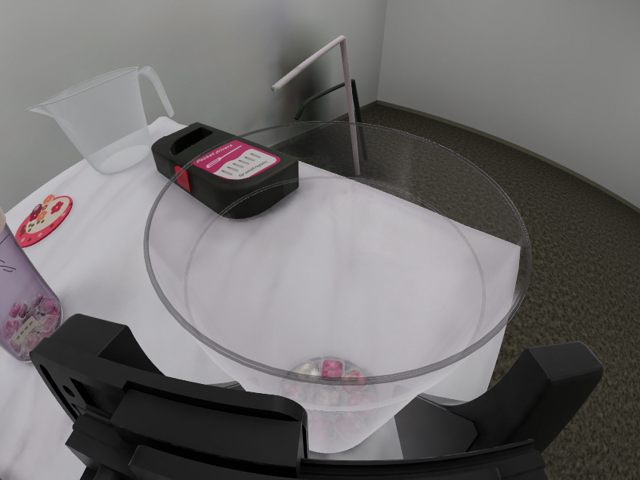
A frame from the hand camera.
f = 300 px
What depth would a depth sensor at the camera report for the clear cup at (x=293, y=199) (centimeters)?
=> 10.9 centimetres
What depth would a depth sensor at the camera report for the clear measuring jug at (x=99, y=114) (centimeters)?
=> 30.5 centimetres
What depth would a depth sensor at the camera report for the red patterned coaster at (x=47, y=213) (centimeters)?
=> 31.3 centimetres
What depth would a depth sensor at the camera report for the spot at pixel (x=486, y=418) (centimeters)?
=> 5.7 centimetres
